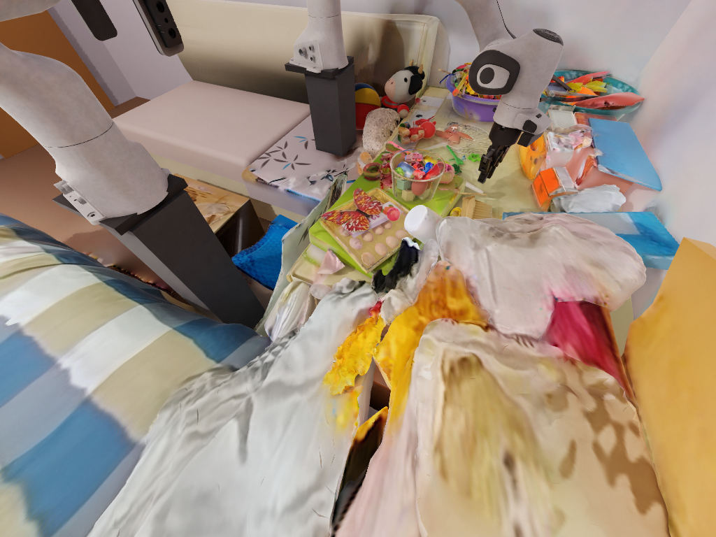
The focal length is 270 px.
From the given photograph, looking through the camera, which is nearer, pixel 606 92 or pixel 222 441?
pixel 222 441

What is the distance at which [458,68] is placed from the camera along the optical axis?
3.882 ft

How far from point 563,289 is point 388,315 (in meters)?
0.300

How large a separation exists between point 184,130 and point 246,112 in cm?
33.1

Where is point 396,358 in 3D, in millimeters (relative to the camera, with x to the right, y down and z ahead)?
(68, 157, 470)

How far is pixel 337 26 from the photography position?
89.7 centimetres

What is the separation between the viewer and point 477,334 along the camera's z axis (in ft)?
1.426

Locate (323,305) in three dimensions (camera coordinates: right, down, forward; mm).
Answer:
(-79, 83, 609)

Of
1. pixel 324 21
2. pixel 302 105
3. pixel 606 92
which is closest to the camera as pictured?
pixel 324 21

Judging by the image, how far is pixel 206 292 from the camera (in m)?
0.762

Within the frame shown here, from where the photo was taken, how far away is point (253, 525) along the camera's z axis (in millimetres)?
399

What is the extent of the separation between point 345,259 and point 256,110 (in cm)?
128.7

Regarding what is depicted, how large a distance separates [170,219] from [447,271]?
1.994 feet

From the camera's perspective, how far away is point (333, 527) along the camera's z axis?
36.2cm

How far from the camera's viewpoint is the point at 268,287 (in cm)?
98.2

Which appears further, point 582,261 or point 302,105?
point 302,105

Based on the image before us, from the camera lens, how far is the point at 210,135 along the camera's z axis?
134.3 centimetres
